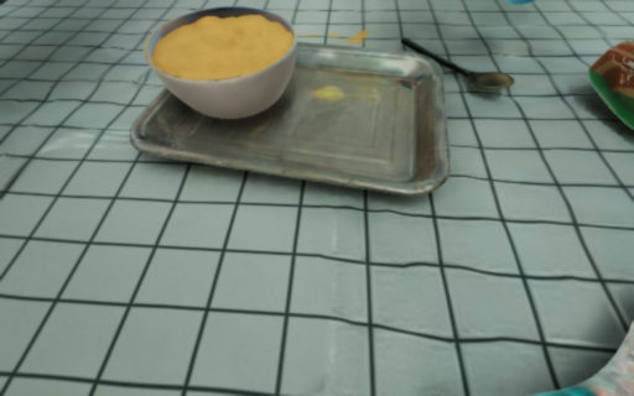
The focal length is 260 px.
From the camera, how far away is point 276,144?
22.0cm

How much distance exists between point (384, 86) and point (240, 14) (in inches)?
5.97

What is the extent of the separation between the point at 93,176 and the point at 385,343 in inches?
9.71

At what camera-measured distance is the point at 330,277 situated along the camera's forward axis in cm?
15.8

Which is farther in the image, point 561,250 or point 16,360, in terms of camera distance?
point 561,250

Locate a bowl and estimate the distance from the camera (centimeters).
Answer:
(221,73), 20.4 centimeters

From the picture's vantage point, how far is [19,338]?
5.70 inches

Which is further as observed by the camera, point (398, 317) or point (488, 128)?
point (488, 128)

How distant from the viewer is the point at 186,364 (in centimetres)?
13.6

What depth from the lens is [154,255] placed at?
170 millimetres

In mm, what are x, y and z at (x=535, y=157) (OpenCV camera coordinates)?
(175, -32, 207)

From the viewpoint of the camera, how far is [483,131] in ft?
0.738

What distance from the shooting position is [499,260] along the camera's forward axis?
162mm

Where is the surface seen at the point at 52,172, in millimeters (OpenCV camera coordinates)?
(-216, -21, 212)

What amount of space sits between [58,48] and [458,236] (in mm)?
490

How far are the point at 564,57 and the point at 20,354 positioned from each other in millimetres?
520

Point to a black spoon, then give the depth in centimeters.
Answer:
[502,79], 25.1 centimeters

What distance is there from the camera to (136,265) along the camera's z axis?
167 millimetres

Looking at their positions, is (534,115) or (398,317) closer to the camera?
(398,317)
